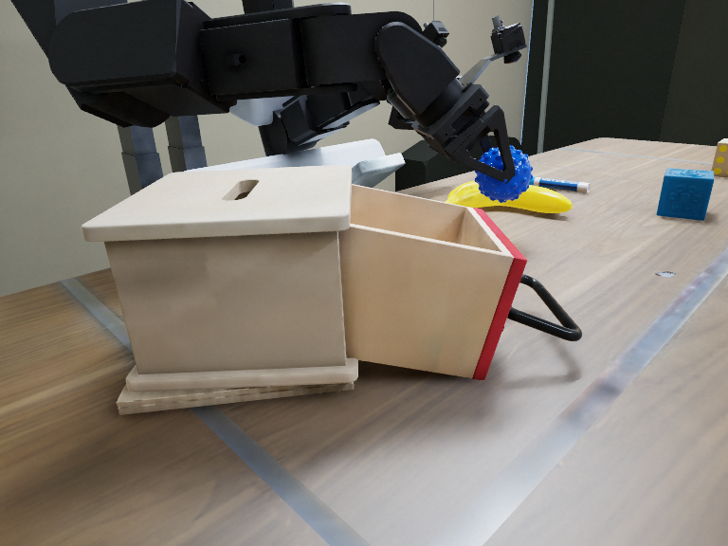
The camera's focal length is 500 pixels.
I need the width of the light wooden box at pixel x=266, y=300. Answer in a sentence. To fit around the light wooden box at pixel x=266, y=300, the fingers should spread 13.4cm.
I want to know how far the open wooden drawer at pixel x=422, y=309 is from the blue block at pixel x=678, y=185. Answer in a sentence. The 3D distance between the open wooden drawer at pixel x=422, y=309 and the blue block at pixel x=678, y=185 comes to 50.2cm.
